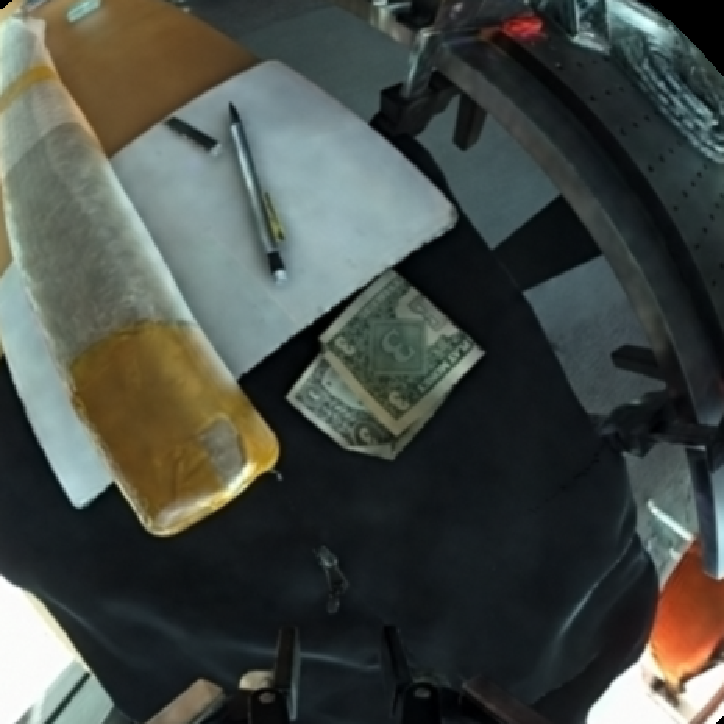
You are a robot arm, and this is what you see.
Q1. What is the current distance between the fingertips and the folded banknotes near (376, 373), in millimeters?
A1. roughly 128mm

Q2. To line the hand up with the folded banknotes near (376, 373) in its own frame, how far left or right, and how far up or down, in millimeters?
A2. right by 19mm; up by 115mm

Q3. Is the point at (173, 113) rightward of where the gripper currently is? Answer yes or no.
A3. no

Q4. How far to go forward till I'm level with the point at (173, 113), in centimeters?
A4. roughly 6.6cm

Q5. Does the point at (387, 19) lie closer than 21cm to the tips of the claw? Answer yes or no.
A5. no

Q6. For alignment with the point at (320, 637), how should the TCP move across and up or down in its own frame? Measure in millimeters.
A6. left by 10mm; down by 47mm

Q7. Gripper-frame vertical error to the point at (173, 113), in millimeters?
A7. up by 314mm

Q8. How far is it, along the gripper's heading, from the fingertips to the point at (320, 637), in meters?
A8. roughly 0.057m

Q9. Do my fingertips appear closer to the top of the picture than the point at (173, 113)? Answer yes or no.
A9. no

